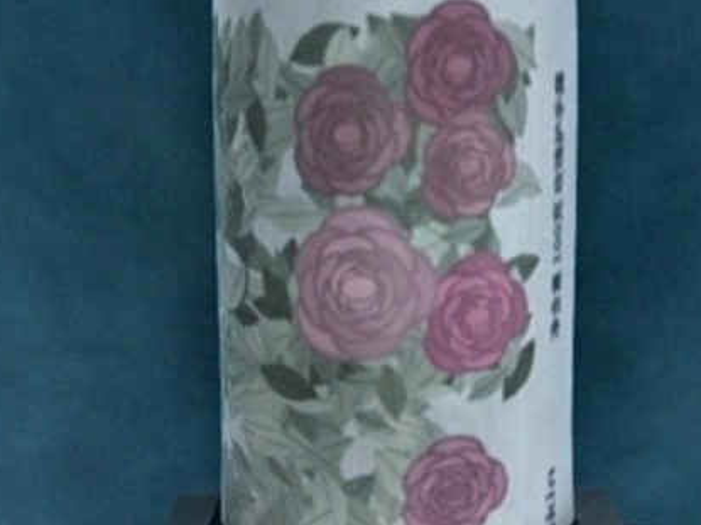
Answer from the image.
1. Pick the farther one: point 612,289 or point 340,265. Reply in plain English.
For point 612,289 versus point 340,265, the deeper object is point 612,289.
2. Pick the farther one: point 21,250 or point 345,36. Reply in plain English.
For point 21,250 versus point 345,36, the deeper object is point 21,250.
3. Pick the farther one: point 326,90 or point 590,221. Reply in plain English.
For point 326,90 versus point 590,221, the deeper object is point 590,221.
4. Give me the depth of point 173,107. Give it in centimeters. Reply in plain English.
Measured from the camera, point 173,107 is 17 centimetres away.
